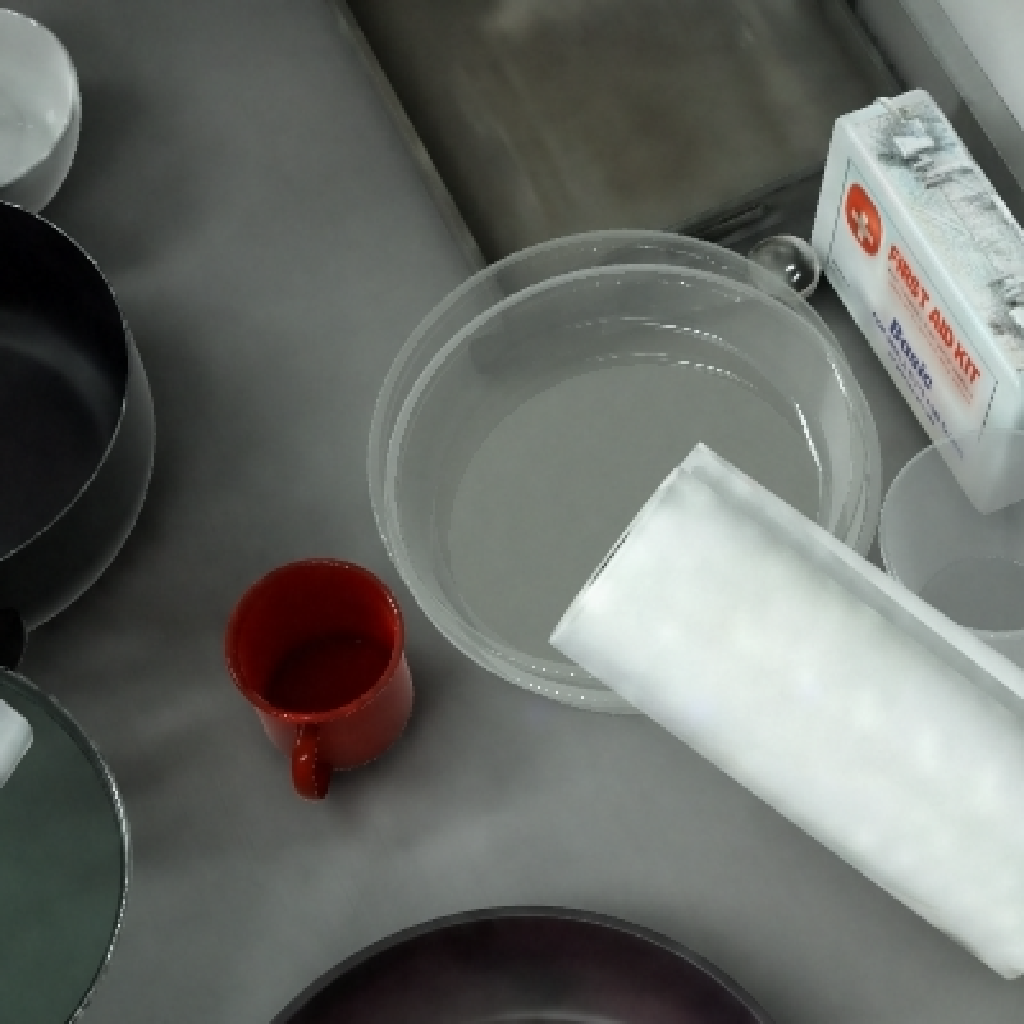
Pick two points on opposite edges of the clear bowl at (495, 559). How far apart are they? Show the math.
Actual span ≈ 26.1 cm
Edge pixels: (394, 567), (816, 313)
Span in the image = √((816 - 394)² + (567 - 313)²) = 493 px
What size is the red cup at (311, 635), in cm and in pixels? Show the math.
Actual span ≈ 11.0 cm
Edge pixels: (276, 571), (378, 755)
Span in the image = √((378 - 276)² + (755 - 571)²) = 210 px
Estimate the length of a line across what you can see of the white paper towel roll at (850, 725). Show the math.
Actual span ≈ 12.3 cm
Edge pixels: (785, 816), (936, 609)
Span in the image = √((936 - 785)² + (816 - 609)²) = 256 px
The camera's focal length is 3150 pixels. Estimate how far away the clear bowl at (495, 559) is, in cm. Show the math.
Depth = focal length × actual span / span in the image = 3150 × 26.1 / 493 = 166.8 cm
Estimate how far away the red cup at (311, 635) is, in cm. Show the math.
Depth = focal length × actual span / span in the image = 3150 × 11.0 / 210 = 165.0 cm
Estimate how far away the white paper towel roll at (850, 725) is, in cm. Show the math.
Depth = focal length × actual span / span in the image = 3150 × 12.3 / 256 = 151.3 cm
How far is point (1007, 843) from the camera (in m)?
1.50
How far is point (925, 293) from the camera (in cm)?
165.1
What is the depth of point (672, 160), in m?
1.81
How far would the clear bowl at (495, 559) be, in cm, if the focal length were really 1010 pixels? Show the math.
Depth = focal length × actual span / span in the image = 1010 × 26.1 / 493 = 53.5 cm
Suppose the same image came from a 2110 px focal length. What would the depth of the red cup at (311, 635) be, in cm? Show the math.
Depth = focal length × actual span / span in the image = 2110 × 11.0 / 210 = 110.5 cm
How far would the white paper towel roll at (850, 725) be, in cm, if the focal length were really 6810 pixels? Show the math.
Depth = focal length × actual span / span in the image = 6810 × 12.3 / 256 = 327.2 cm
